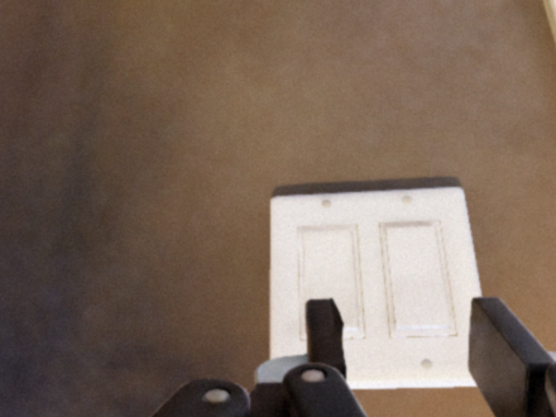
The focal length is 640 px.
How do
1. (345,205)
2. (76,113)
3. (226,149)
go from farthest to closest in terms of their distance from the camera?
(76,113)
(226,149)
(345,205)

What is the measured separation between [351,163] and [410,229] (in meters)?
0.059

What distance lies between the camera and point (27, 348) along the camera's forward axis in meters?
0.356

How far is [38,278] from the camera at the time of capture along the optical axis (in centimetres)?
37.6

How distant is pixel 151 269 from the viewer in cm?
37.2

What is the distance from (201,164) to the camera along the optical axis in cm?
40.4

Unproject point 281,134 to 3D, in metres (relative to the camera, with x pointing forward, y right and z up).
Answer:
(0.409, 0.002, 0.047)

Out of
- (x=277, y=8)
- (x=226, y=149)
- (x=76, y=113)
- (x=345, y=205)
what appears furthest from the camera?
(x=277, y=8)

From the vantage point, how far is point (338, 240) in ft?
1.181

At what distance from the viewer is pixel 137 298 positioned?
0.364 metres

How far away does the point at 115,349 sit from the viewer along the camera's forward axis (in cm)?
35.0

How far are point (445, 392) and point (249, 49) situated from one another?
25.9 centimetres

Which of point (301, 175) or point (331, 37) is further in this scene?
point (331, 37)

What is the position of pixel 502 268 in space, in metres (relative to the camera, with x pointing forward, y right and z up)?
(0.350, 0.121, -0.032)

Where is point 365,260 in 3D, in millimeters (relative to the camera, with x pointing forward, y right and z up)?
(354, 48, -29)

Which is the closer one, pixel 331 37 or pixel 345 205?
pixel 345 205

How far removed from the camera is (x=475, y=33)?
17.05 inches

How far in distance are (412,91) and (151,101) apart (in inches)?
6.82

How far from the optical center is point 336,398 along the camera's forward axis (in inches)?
4.51

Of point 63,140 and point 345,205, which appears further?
point 63,140

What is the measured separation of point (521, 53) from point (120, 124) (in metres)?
0.267

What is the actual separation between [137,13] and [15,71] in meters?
0.097

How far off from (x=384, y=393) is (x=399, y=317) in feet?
0.126
